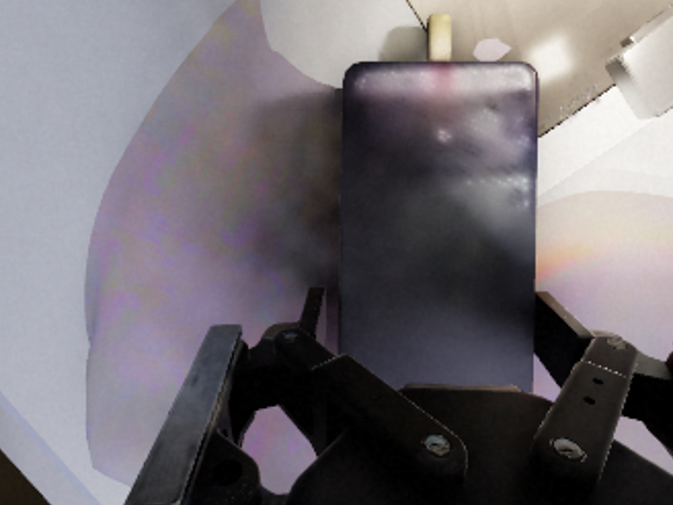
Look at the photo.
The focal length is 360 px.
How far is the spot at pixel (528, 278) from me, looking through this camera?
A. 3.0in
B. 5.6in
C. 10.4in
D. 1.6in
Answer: B
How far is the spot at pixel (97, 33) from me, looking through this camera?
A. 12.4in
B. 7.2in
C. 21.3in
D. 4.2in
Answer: B
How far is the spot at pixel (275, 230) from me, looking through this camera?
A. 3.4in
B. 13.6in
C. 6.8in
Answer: C
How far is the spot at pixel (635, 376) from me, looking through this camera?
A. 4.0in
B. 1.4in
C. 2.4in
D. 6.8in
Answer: A
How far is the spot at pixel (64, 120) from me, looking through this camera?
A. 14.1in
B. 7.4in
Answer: B
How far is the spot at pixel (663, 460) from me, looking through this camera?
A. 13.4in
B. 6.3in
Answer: B
